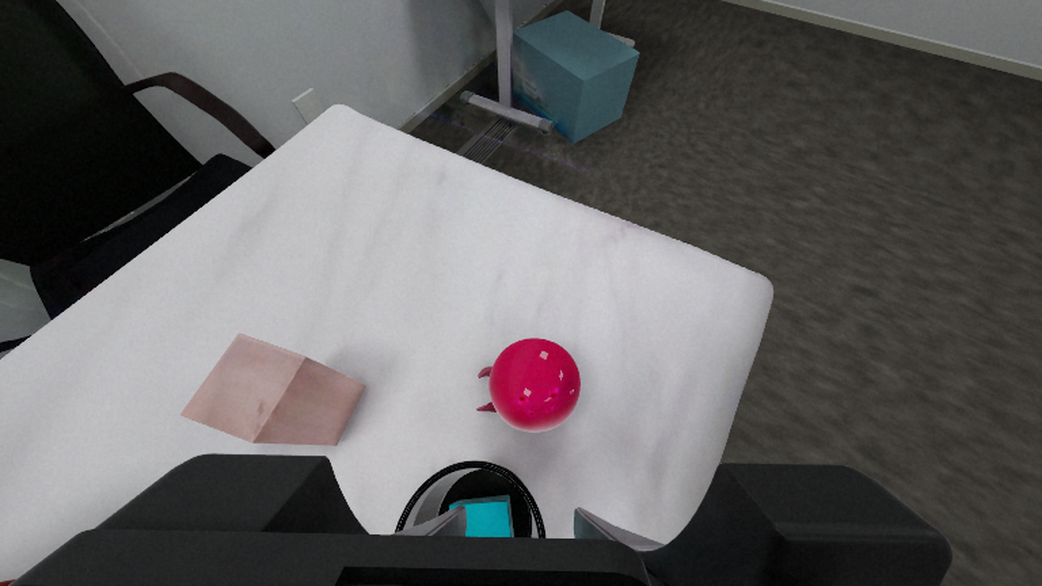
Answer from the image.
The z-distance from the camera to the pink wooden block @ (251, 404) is 21.9 cm.
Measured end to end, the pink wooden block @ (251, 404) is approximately 11.3 cm.
